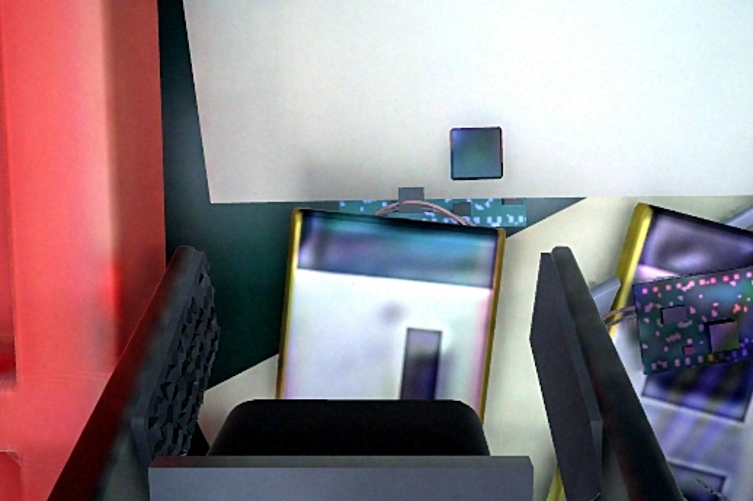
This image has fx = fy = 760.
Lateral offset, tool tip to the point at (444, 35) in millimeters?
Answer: right 18
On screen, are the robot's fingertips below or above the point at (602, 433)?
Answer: above
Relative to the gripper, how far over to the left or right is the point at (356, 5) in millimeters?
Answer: left 5
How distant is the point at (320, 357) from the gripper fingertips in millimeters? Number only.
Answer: 43
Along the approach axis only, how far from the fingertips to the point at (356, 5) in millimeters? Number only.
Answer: 73
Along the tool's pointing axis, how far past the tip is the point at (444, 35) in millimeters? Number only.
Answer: 69
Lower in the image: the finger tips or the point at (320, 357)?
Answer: the point at (320, 357)
